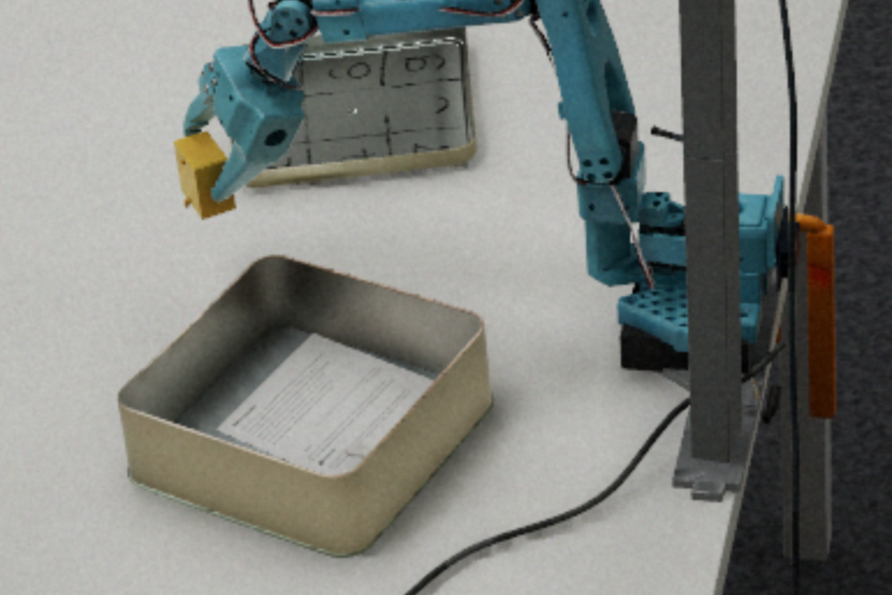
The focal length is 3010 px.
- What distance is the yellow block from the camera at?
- ~1.92m
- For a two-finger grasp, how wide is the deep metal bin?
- ~0.19m
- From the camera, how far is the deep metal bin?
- ~1.91m
